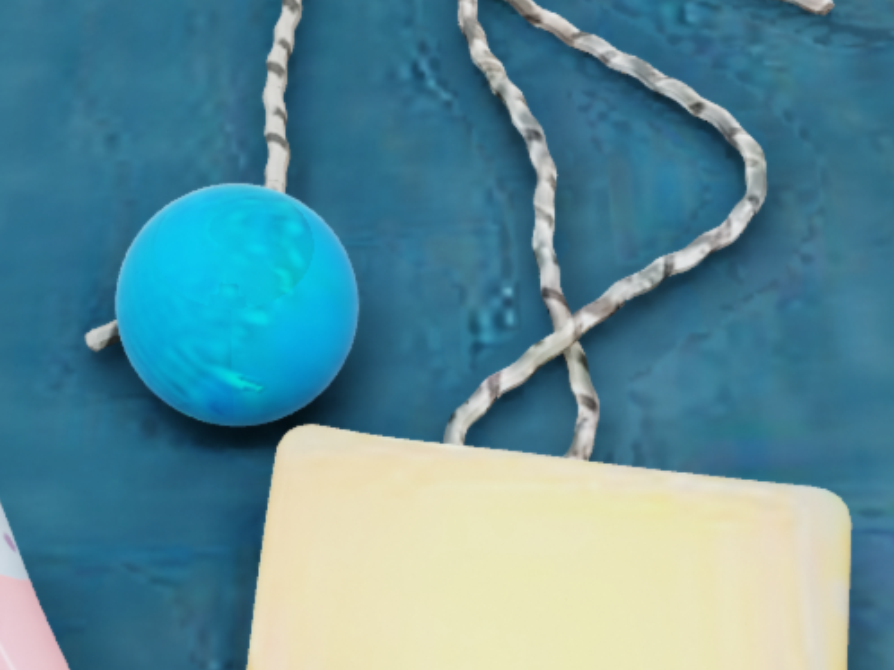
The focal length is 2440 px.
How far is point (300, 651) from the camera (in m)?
0.444
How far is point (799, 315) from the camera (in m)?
0.535
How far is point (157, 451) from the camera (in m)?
0.507
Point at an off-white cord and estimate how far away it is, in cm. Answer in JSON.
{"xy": [277, 88], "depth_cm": 55.4}
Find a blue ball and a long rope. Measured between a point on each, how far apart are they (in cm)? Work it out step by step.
Blue ball: at (261, 311), depth ≈ 47.6 cm
Long rope: at (564, 335), depth ≈ 51.8 cm
Gap in the image plane ≈ 6.1 cm
Depth gap = 51.8 − 47.6 = 4.2 cm
Total distance = √(gap in the image plane² + depth gap²) = √(6.1² + 4.2²) = 7.4 cm
